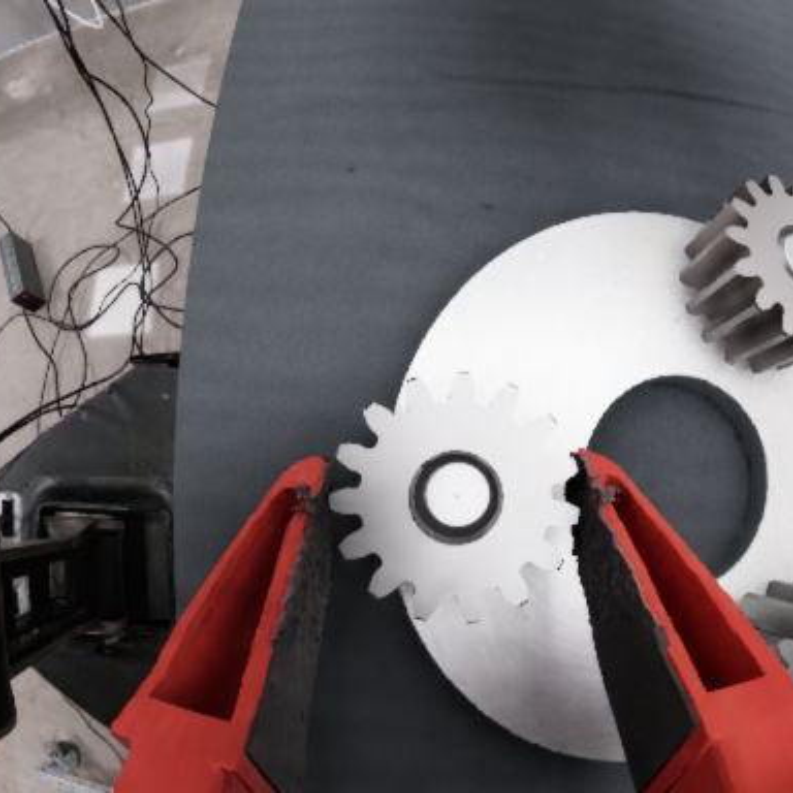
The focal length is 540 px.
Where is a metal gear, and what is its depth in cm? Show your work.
Position in the image: (391, 469)
Opposite edges: (326, 497), (550, 497)
Size in the image = 550 - 326 = 224 px
True size ≈ 3.7 cm
Depth = focal length × true size / size in the image = 540 × 3.7 / 224 = 8.9 cm
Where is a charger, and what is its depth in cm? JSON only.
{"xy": [21, 257], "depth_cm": 107.2}
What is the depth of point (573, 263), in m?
0.12
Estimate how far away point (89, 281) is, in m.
1.12
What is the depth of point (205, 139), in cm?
117.8
